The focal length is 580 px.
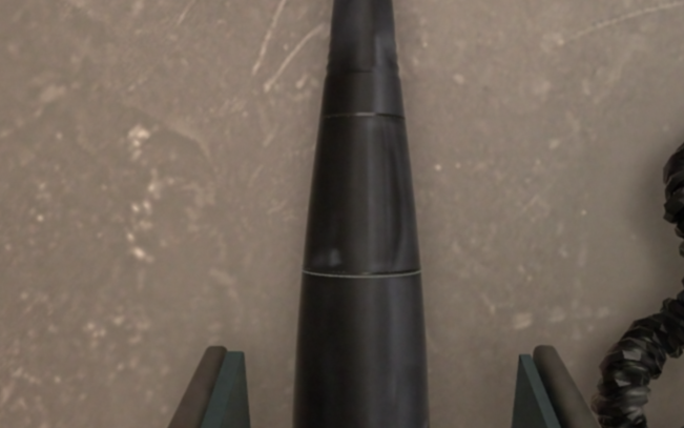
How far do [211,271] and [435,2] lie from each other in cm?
8.3

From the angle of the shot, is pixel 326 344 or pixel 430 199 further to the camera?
pixel 430 199

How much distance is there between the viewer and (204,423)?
0.301 feet

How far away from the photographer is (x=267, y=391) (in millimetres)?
142

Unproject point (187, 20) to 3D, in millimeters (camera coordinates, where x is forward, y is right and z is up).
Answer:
(135, -36, 46)

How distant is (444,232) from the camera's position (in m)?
0.138

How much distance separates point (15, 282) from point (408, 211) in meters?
0.095

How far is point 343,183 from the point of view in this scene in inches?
4.52

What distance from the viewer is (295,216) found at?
0.139 meters

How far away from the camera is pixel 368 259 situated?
0.371ft

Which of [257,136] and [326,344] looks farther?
[257,136]

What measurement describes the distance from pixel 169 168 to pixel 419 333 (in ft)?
0.227

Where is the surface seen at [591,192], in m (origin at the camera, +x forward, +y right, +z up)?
(0.136, 0.059, 0.005)

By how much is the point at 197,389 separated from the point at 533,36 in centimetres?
10.4

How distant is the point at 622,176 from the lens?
0.443 ft

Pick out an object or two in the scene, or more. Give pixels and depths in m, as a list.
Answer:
- black rotary handpiece (366, 422): 0.112 m

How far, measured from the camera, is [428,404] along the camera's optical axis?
0.122 metres
